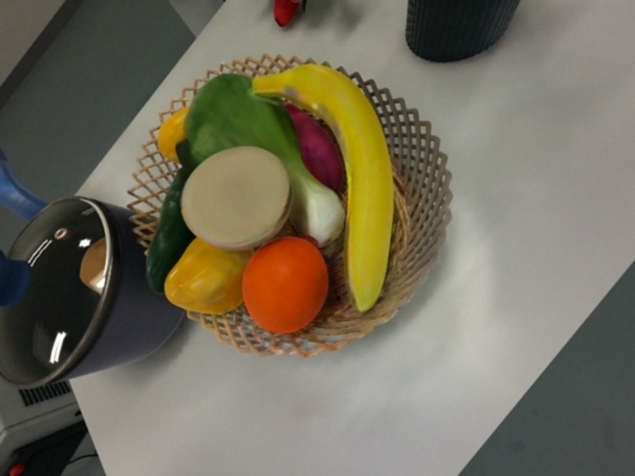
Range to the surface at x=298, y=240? about 0.167 m
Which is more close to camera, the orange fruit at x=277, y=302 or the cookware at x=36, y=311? the orange fruit
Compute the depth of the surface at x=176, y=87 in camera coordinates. about 0.357 m
